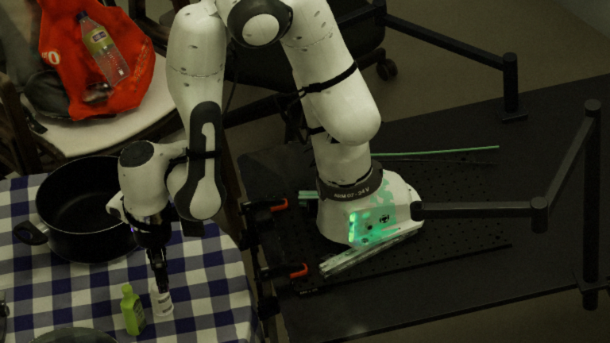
<question>Who's farther from the camera here, the water bottle at <92, 41> or the green bottle at <130, 307>? Format: JSON</question>
<answer>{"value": "water bottle"}</answer>
<question>How far from the camera would you say the spot at <419, 151> is, in centimeters? Format: JSON</question>
<answer>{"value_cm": 392}</answer>
<question>Which has the larger distance to the camera, the spot at <350, 173> or the spot at <10, 167>? Format: JSON</question>
<answer>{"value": "spot at <10, 167>"}</answer>
<question>Tell which is farther away: the spot at <338, 221> or the spot at <53, 156>. Format: JSON</question>
<answer>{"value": "spot at <53, 156>"}</answer>
<question>Estimate the distance from the camera to the spot at <53, 209>. (in centimeters) Format: JSON</question>
<answer>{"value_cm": 393}</answer>
<question>Checking: how far is the spot at <388, 98> from my camera right now, in centimeters? Format: JSON</question>
<answer>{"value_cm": 527}</answer>
